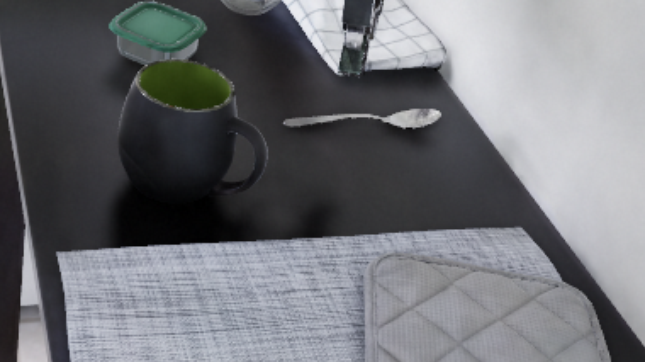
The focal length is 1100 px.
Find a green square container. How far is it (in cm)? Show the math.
Location: (153, 26)
Edges: (115, 18), (195, 50)
Size in the image = sqrt((195 - 115)**2 + (50 - 18)**2) = 86 px
Actual size ~ 9.6 cm
Distance from the camera = focal length * actual size / size in the image = 1100 * 9.6 / 86 = 122.8 cm
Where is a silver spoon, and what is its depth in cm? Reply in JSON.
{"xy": [411, 116], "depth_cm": 119.8}
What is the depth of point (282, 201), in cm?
103.9
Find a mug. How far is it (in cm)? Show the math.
Location: (187, 165)
Edges: (175, 59), (201, 198)
Size in the image = sqrt((201 - 175)**2 + (198 - 59)**2) = 141 px
Actual size ~ 12.9 cm
Distance from the camera = focal length * actual size / size in the image = 1100 * 12.9 / 141 = 100.6 cm
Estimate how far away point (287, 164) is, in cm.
109.2
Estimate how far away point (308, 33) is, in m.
1.32
